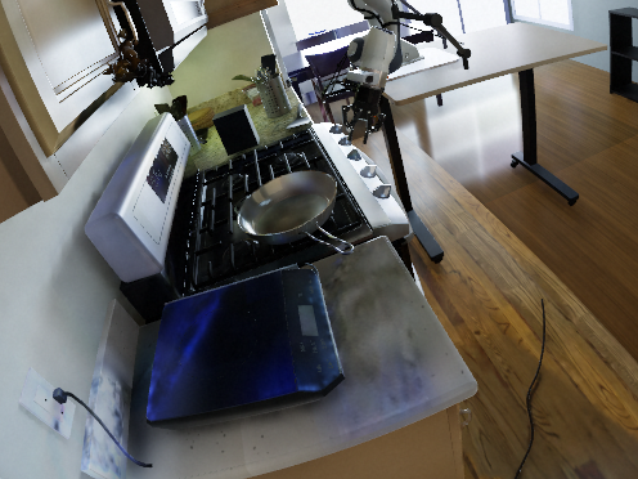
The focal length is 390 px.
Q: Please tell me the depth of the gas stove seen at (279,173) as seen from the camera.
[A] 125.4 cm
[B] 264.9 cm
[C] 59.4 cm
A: A
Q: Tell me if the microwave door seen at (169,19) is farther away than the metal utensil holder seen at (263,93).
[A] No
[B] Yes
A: A
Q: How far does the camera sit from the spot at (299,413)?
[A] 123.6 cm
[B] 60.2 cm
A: B
